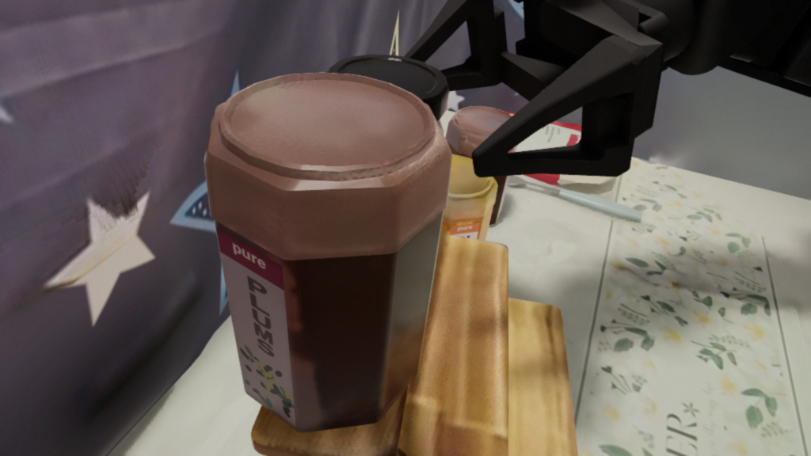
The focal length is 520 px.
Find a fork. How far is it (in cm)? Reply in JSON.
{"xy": [629, 211], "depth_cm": 58.3}
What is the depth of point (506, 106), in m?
0.750
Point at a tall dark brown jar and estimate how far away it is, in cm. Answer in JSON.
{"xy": [336, 336], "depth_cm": 15.6}
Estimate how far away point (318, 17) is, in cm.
43.4
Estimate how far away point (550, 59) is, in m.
0.316
